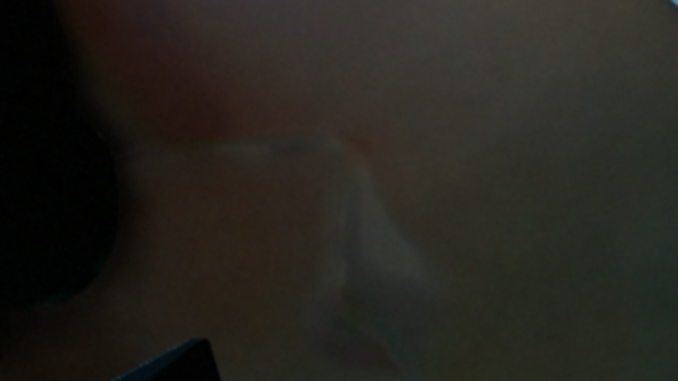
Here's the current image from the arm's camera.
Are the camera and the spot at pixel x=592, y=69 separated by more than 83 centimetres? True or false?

false

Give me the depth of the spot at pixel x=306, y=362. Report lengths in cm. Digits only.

43.2

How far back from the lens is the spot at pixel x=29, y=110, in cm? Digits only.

44.6

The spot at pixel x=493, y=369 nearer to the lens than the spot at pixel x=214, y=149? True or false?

true

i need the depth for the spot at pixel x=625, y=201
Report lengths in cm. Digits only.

35.5

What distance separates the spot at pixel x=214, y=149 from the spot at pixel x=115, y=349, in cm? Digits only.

17.1

